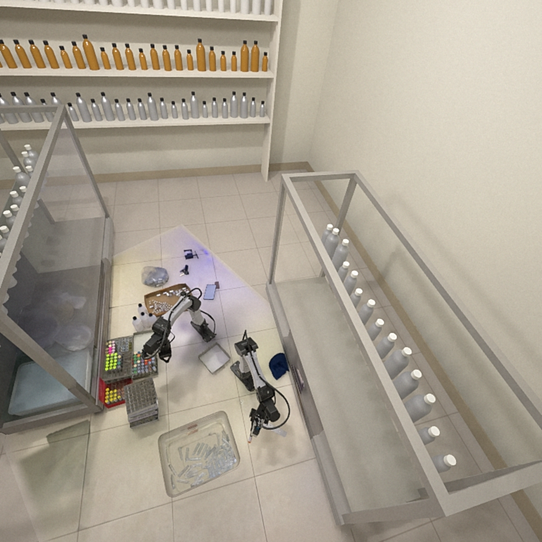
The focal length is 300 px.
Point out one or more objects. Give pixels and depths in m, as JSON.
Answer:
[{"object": "grid box", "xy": [135, 392], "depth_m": 1.556}, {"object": "shallow cardboard box", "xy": [219, 360], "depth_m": 1.908}, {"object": "clear plastic tray", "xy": [179, 436], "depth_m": 1.610}]

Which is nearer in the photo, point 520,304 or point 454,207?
point 520,304

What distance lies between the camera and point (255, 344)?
149.4 cm

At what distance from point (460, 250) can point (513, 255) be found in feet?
0.937

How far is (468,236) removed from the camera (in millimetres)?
1599

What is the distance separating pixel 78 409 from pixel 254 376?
0.925m

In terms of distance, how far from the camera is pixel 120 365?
169.5 cm

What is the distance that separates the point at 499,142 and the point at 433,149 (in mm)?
395

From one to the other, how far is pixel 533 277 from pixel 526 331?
259 millimetres

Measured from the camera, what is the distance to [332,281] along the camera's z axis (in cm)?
109.2

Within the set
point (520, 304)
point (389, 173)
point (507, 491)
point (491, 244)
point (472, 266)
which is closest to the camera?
point (507, 491)

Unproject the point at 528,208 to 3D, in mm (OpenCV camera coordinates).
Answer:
(1119, -272, 1296)

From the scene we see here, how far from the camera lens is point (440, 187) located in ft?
5.678

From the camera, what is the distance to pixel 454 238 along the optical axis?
168.7 centimetres

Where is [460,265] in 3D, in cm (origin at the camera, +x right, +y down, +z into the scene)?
(106.4, -3.0, 167.2)

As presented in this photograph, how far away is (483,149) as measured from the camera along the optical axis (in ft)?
4.754

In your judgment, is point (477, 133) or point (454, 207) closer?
point (477, 133)

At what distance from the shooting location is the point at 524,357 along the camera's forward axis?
4.598 feet
